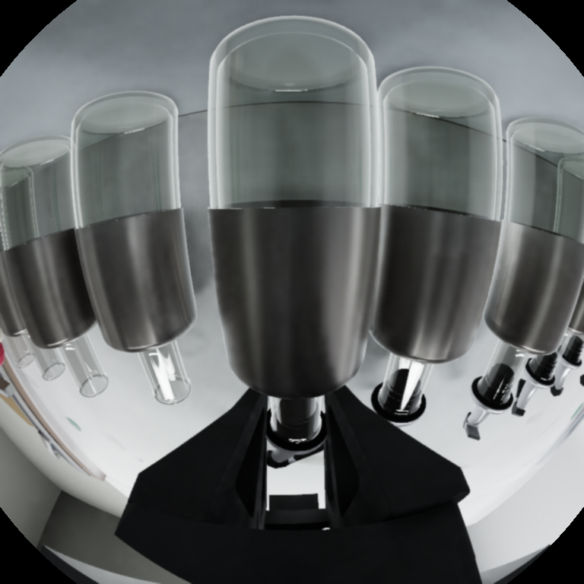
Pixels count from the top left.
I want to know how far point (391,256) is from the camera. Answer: 8.3 cm
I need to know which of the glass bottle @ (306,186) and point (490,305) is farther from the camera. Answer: point (490,305)
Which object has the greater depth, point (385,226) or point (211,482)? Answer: point (385,226)
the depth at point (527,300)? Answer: 7.6 cm
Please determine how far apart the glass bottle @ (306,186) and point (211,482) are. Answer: 6.6 cm
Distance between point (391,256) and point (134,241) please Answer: 9.4 cm
